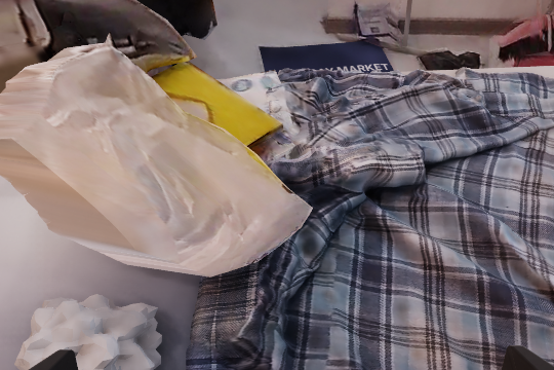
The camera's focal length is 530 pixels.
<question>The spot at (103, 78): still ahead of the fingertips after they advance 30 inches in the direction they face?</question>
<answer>No</answer>
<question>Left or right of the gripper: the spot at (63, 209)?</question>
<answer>Left</answer>
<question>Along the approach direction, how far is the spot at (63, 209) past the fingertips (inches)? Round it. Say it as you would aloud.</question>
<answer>Eleven inches</answer>
